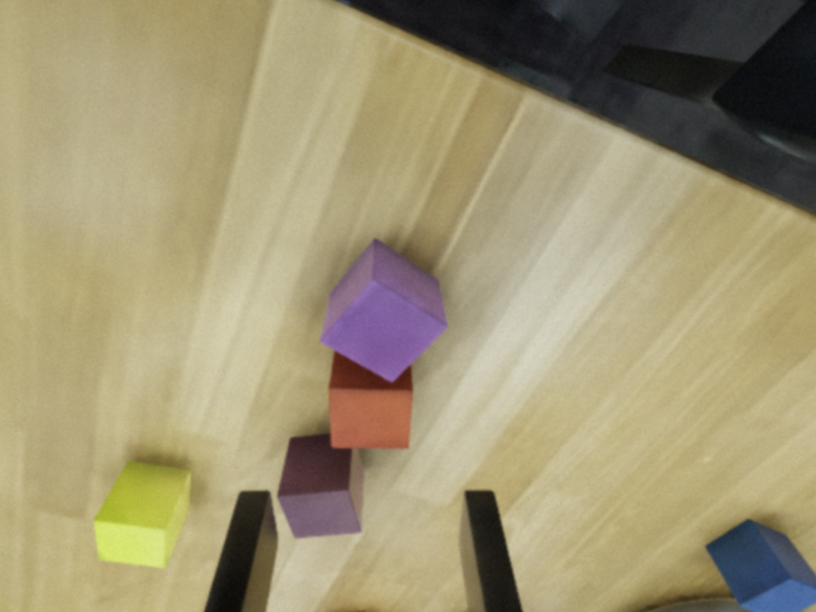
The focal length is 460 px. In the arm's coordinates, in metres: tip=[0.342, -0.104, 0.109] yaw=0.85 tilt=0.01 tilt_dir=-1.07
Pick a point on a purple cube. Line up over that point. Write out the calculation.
Purple cube: pixel (380, 322)
Where the gripper would land: (371, 420)
Error right in the image ≈ 0.002 m
Error up in the image ≈ 0.037 m
Image right, in the arm's axes = (cos(yaw), sin(yaw)) = (cos(0.85), sin(0.85)) = (0.660, 0.751)
Image up, in the arm's axes = (-sin(yaw), cos(yaw)) = (-0.751, 0.660)
Move = error right · image right + error up · image up = 0.002 · (0.660, 0.751) + 0.037 · (-0.751, 0.660) = (-0.026, 0.026) m
Goal = tip + move = (0.342, -0.104) + (-0.026, 0.026) = (0.316, -0.078) m
Distance to move = √((-0.026)² + 0.026²) = 0.037 m
Lined up before the move (within 0.02 m)? 0.037 ≥ 0.02, so no
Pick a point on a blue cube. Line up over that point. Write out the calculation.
Blue cube: pixel (765, 581)
Where the gripper would land: (371, 420)
Error right in the image ≈ 0.161 m
Error up in the image ≈ -0.097 m
Image right, in the arm's axes = (cos(yaw), sin(yaw)) = (cos(0.85), sin(0.85)) = (0.660, 0.751)
Image up, in the arm's axes = (-sin(yaw), cos(yaw)) = (-0.751, 0.660)
Move = error right · image right + error up · image up = 0.161 · (0.660, 0.751) + (-0.097) · (-0.751, 0.660) = (0.179, 0.057) m
Goal = tip + move = (0.342, -0.104) + (0.179, 0.057) = (0.521, -0.047) m
Distance to move = √(0.179² + 0.057²) = 0.188 m
Lined up before the move (within 0.02 m)? 0.188 ≥ 0.02, so no
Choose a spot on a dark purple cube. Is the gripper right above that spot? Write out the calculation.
Dark purple cube: pixel (312, 507)
Where the gripper would land: (371, 420)
Error right in the image ≈ -0.022 m
Error up in the image ≈ -0.043 m
Image right, in the arm's axes = (cos(yaw), sin(yaw)) = (cos(0.85), sin(0.85)) = (0.660, 0.751)
Image up, in the arm's axes = (-sin(yaw), cos(yaw)) = (-0.751, 0.660)
Move = error right · image right + error up · image up = -0.022 · (0.660, 0.751) + (-0.043) · (-0.751, 0.660) = (0.018, -0.045) m
Goal = tip + move = (0.342, -0.104) + (0.018, -0.045) = (0.360, -0.149) m
Distance to move = √(0.018² + (-0.045)²) = 0.048 m
Lined up (within 0.02 m)? 0.048 ≥ 0.02, so no
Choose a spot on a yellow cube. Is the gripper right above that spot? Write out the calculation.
Yellow cube: pixel (150, 513)
Where the gripper would land: (371, 420)
Error right in the image ≈ -0.084 m
Error up in the image ≈ -0.055 m
Image right, in the arm's axes = (cos(yaw), sin(yaw)) = (cos(0.85), sin(0.85)) = (0.660, 0.751)
Image up, in the arm's axes = (-sin(yaw), cos(yaw)) = (-0.751, 0.660)
Move = error right · image right + error up · image up = -0.084 · (0.660, 0.751) + (-0.055) · (-0.751, 0.660) = (-0.014, -0.099) m
Goal = tip + move = (0.342, -0.104) + (-0.014, -0.099) = (0.328, -0.203) m
Distance to move = √((-0.014)² + (-0.099)²) = 0.100 m
Lined up (within 0.02 m)? 0.100 ≥ 0.02, so no
